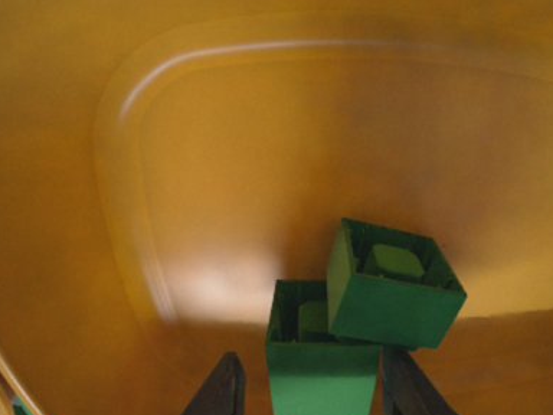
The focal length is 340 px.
Relative to the hand, does the point at (170, 42) fall on the left or right?
Answer: left
aim check on the point at (160, 157), tolerance 0.04m
Write 1 for yes and 0 for no.
Answer: 0
How far ahead of the fingertips is the point at (170, 42), measured along the gripper's pointing direction?
Answer: 0.033m
